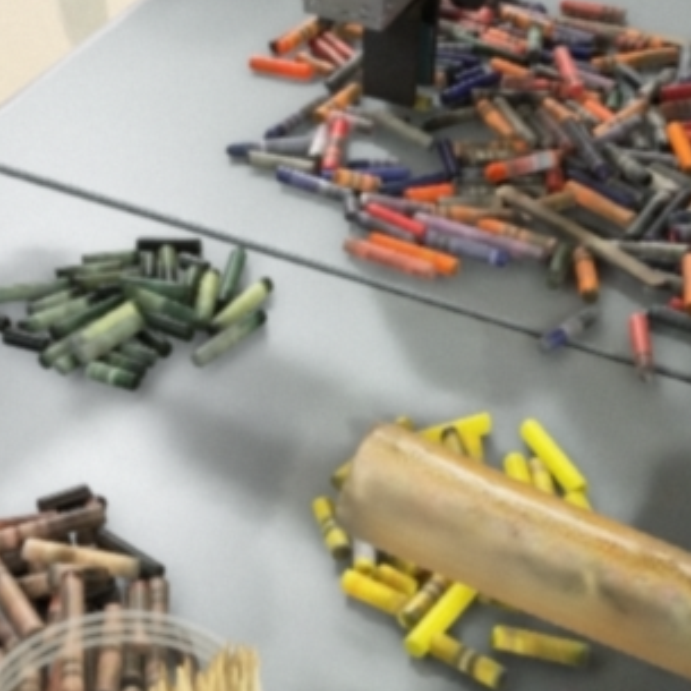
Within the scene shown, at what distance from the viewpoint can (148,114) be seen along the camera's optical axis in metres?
0.878

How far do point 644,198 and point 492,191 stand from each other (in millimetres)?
75

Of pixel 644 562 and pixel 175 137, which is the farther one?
pixel 175 137

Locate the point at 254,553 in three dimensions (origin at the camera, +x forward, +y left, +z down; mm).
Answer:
(627, 35, 81)

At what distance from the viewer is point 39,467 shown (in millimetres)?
662

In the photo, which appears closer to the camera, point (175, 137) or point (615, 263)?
point (615, 263)

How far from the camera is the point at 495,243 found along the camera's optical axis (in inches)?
30.57

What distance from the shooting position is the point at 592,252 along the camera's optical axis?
76.7 cm

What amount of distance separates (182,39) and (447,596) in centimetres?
45.8

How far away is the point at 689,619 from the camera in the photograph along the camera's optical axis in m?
0.476

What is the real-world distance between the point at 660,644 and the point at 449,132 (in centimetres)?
43.7

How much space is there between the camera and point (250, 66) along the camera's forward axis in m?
0.912

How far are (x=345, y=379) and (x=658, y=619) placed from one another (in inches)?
10.05

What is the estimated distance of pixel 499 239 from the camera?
77.6 centimetres

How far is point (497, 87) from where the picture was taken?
903 millimetres

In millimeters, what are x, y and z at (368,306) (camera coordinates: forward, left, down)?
(747, -10, -18)

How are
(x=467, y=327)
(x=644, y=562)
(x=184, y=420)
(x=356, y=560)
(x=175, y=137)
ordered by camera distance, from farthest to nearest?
(x=175, y=137)
(x=467, y=327)
(x=184, y=420)
(x=356, y=560)
(x=644, y=562)

